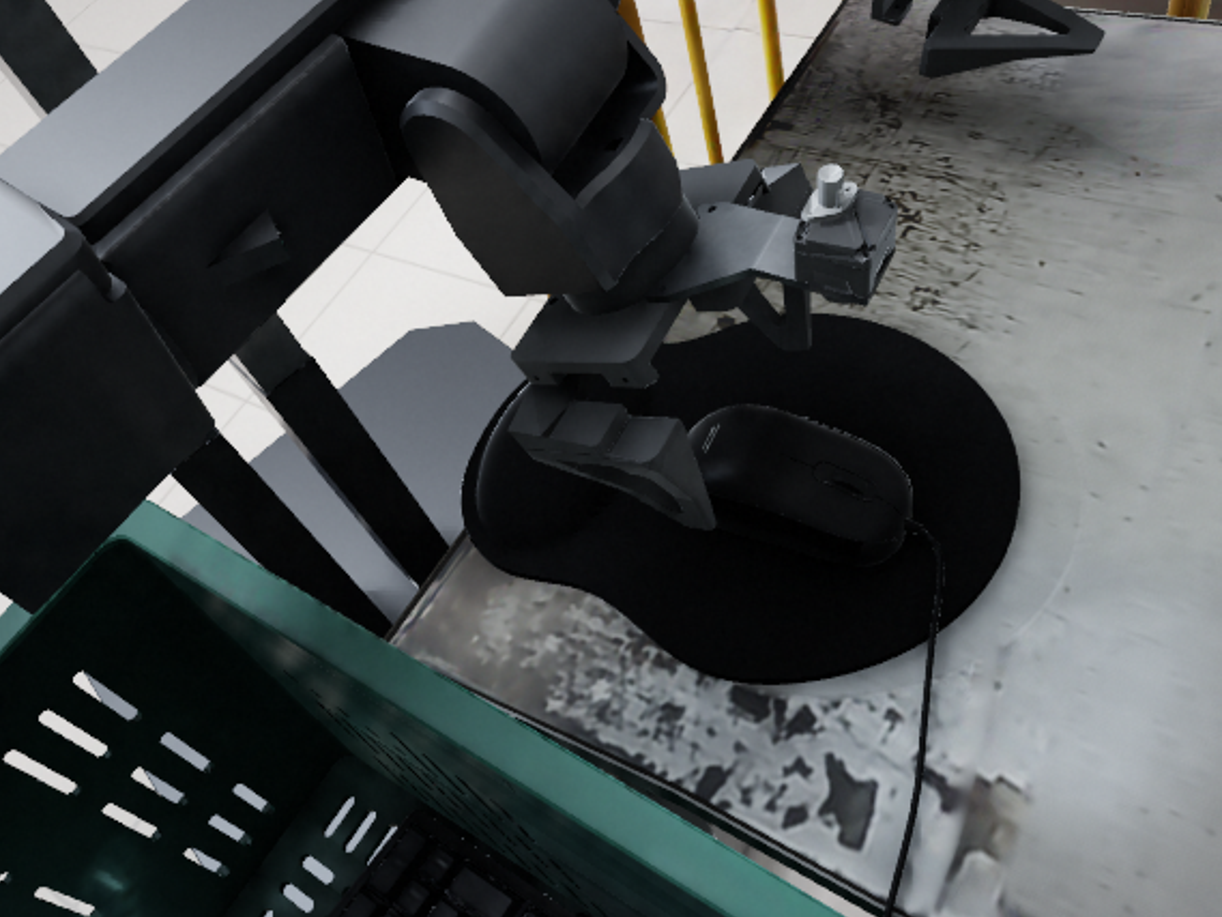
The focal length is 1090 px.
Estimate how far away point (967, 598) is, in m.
0.430
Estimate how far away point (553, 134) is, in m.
0.336
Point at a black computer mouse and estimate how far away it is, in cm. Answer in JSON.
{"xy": [769, 467], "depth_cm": 44.7}
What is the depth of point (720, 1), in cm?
205.8
